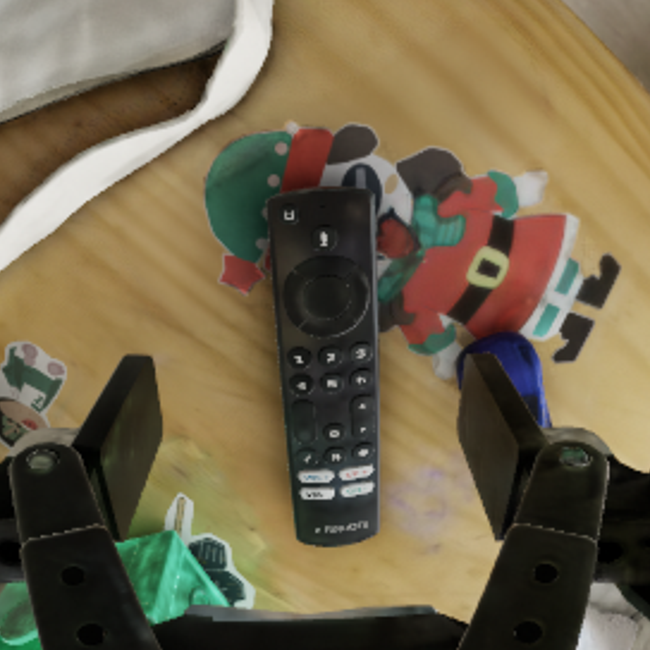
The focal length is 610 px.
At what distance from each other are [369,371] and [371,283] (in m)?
0.034

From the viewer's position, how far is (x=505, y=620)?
0.057m

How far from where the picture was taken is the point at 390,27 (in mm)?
190

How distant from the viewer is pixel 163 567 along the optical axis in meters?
0.245

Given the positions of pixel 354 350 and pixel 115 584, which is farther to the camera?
pixel 354 350

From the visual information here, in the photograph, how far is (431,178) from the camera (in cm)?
21.0

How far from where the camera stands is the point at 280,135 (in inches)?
8.04

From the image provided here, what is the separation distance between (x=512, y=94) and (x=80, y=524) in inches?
7.56

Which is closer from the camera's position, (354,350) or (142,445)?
(142,445)

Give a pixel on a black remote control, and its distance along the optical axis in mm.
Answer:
(333, 493), 244 mm

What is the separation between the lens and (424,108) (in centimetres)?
20.1

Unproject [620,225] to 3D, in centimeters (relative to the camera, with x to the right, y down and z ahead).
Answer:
(11.6, -3.5, 21.8)

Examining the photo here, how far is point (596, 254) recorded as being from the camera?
0.222m

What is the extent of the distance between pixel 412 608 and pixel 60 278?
0.200 metres

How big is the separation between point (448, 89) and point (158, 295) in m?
0.131

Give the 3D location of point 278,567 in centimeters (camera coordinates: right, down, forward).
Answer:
(-2.1, 11.8, 28.2)

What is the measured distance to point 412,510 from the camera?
0.268 m

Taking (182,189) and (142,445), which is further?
(182,189)
